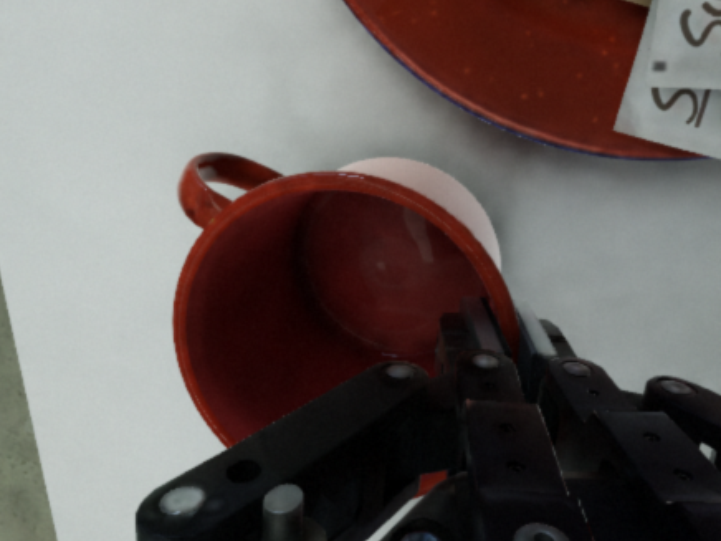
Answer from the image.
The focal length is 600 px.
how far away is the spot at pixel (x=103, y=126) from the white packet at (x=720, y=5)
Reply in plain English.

From the white packet at (x=720, y=5) to the spot at pixel (x=103, y=126) it is 23.1 cm.

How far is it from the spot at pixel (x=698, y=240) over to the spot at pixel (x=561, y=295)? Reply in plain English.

The spot at pixel (x=698, y=240) and the spot at pixel (x=561, y=295) are 5.4 cm apart.

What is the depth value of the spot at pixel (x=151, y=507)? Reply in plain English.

The spot at pixel (x=151, y=507) has a depth from the camera of 8.1 cm.

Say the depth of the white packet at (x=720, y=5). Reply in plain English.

Along the camera's viewing axis, the white packet at (x=720, y=5) is 17.6 cm out.

